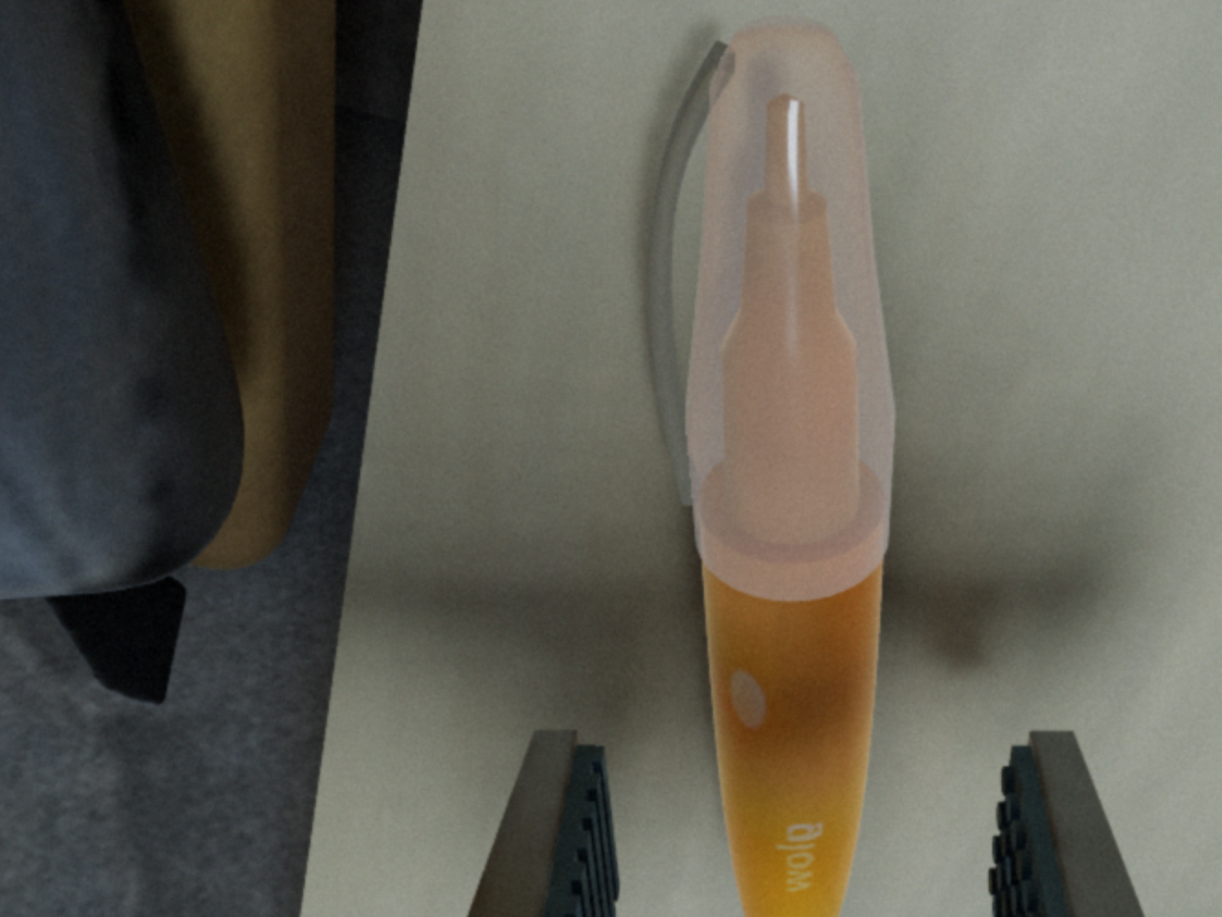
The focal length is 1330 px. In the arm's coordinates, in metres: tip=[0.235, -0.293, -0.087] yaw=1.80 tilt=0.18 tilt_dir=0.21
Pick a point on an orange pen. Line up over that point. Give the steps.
Orange pen: at (772, 776)
Spot straight below the gripper: (802, 736)
Offset right in the image ≈ -0.004 m
Offset up in the image ≈ -0.007 m
Image right, in the arm's axes = (cos(yaw), sin(yaw)) = (cos(1.80), sin(1.80)) = (-0.227, 0.974)
Image up, in the arm's axes = (-sin(yaw), cos(yaw)) = (-0.974, -0.227)
Move = offset right × image right + offset up × image up = -0.004 × (-0.227, 0.974) + (-0.007) × (-0.974, -0.227) = (0.008, -0.002) m
Goal = tip + move = (0.235, -0.293) + (0.008, -0.002) = (0.243, -0.295) m
Length of the move = √(0.008² + (-0.002)²) = 0.008 m
Lined up before the move (within 0.02 m)? 0.008 < 0.02, so yes
